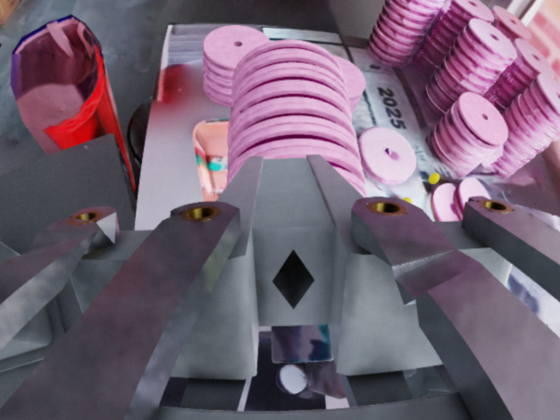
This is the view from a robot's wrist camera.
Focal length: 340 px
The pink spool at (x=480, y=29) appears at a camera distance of 39.3 centimeters.
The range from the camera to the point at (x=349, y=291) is 4.7 centimeters.
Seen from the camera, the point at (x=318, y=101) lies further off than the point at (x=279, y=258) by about 14.0 centimeters.
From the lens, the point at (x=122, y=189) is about 55.8 centimeters away.
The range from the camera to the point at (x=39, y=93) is 59.5 centimeters.
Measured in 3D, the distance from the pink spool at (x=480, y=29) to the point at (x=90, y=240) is 54.4 centimeters.
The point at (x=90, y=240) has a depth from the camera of 4.2 centimeters.
